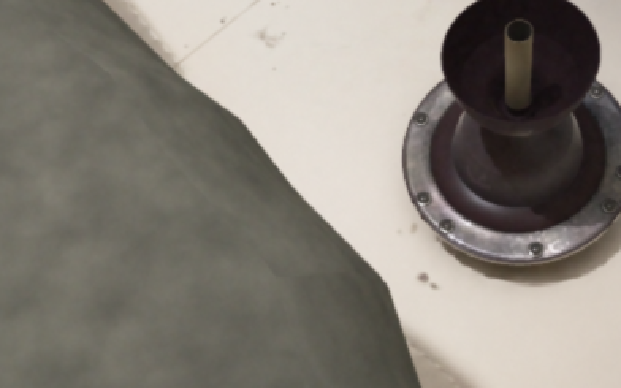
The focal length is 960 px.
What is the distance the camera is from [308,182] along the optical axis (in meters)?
0.921

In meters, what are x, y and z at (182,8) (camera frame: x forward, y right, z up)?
(1.025, -0.137, 0.200)

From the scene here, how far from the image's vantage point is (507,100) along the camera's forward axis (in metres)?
0.738

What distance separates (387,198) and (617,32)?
27.2 cm

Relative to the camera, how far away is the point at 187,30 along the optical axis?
1.013 metres

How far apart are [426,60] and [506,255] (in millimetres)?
235

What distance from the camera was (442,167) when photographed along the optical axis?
2.753 ft

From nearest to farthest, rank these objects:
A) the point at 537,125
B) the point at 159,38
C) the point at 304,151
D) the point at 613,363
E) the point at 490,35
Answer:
the point at 537,125
the point at 490,35
the point at 613,363
the point at 304,151
the point at 159,38

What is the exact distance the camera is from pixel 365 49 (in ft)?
3.164

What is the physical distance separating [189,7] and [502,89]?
40.6 cm

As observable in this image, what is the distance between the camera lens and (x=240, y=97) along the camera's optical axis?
97.1 centimetres

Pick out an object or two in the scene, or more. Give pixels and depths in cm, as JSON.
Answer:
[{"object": "hourglass-shaped pedestal", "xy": [496, 227], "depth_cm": 81.4}]

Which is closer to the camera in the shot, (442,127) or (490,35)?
(490,35)

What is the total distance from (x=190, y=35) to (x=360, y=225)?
28.7cm

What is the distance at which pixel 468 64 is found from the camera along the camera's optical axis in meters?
0.734

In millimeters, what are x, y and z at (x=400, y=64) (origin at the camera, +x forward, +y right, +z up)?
(951, 89, 129)

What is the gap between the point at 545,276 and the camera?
2.774 ft

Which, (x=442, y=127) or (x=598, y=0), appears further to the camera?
(x=598, y=0)
